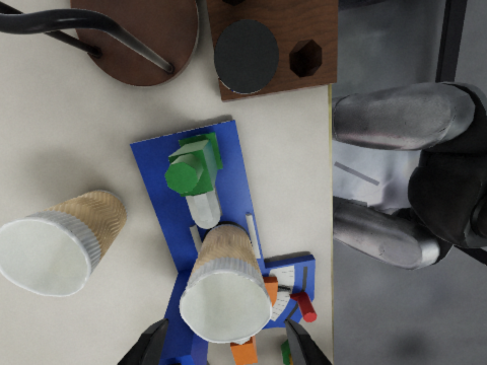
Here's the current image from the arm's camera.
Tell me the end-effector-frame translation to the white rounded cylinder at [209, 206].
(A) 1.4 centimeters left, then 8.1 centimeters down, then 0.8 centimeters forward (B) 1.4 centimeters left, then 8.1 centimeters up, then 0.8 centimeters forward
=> (B)
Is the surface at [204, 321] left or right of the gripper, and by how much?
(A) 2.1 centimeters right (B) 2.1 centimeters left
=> (B)
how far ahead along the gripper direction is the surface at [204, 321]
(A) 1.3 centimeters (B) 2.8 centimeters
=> (B)
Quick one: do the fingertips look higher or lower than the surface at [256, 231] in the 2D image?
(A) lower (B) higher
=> (A)
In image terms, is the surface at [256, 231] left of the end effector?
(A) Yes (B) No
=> (B)
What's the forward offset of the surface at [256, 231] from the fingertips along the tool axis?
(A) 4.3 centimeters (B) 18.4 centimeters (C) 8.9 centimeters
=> (C)
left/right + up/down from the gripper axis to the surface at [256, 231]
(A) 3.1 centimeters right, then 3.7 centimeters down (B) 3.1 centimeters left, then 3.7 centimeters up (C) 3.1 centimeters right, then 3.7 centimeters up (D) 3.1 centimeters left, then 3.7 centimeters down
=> (C)
